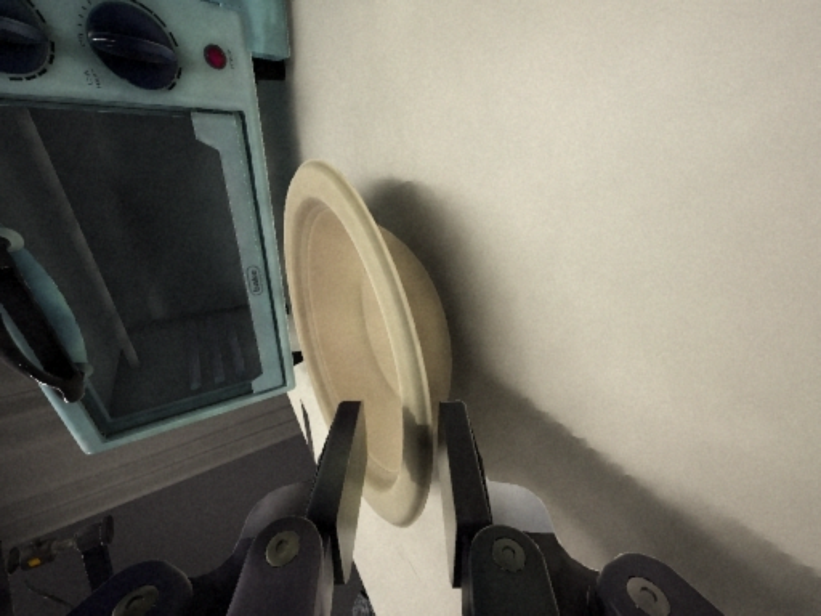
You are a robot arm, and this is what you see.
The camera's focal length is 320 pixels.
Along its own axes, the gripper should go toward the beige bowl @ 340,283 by 4 centimeters to the left and 1 centimeter up.
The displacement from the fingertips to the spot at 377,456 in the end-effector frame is 1 centimeter to the left, 6 centimeters down and 5 centimeters forward.
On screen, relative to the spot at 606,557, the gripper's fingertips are higher.
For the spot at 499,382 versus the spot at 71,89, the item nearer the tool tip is the spot at 499,382.
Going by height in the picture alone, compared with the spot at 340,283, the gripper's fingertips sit lower.
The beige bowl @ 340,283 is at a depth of 20 centimeters.
